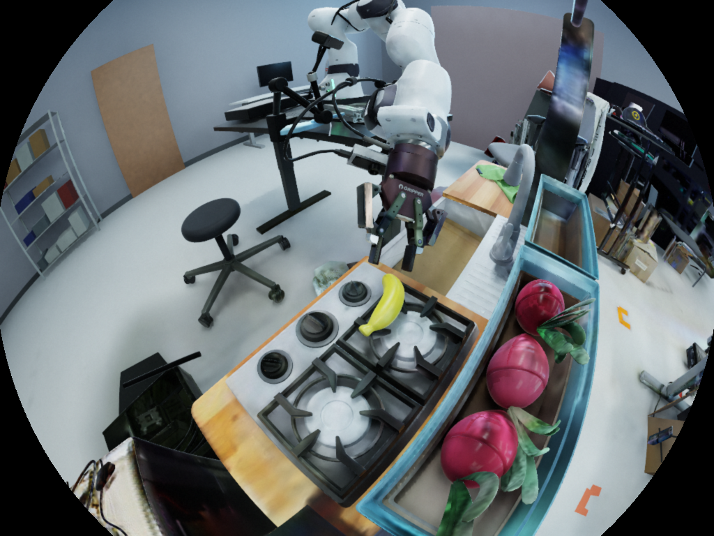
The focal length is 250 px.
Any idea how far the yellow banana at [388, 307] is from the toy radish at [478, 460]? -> 8.3 in
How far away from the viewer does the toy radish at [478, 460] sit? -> 3.7 in
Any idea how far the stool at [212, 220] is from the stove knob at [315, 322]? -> 33.4 in
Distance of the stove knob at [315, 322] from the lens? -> 12.6 in
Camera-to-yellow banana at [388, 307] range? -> 11.7 in
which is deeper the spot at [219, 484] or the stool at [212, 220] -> The stool at [212, 220]
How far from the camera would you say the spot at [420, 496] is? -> 4.5 in
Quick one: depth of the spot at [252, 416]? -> 9.7 in
